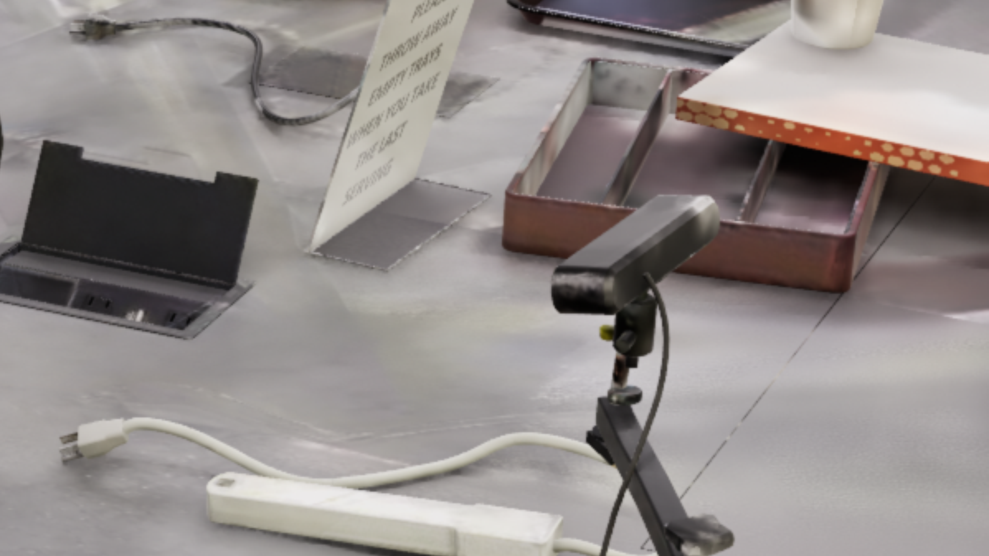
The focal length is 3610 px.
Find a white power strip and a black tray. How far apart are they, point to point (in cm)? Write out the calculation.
White power strip: pixel (377, 522), depth ≈ 253.9 cm
Black tray: pixel (730, 12), depth ≈ 364.5 cm
Gap across the image ≈ 64.8 cm
Depth gap = 364.5 − 253.9 = 110.6 cm
Total distance = √(gap across the image² + depth gap²) = √(64.8² + 110.6²) = 128.2 cm
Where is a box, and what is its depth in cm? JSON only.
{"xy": [910, 122], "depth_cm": 315.6}
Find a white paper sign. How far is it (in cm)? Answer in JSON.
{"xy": [420, 42], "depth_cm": 304.6}
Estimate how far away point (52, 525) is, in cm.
258.7
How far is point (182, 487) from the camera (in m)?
2.646
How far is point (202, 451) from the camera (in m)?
2.702
